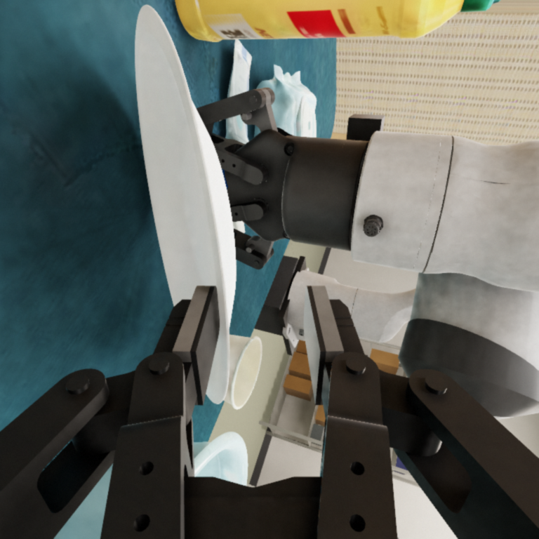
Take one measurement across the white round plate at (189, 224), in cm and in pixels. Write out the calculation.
Real span: about 15.6 cm
Edge pixels: (154, 9), (225, 392)
Apparent span = sqrt((225 - 154)^2 + (392 - 9)^2) = 390 px
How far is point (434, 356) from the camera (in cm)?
25.4
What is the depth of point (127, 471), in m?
0.063
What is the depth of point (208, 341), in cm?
11.7
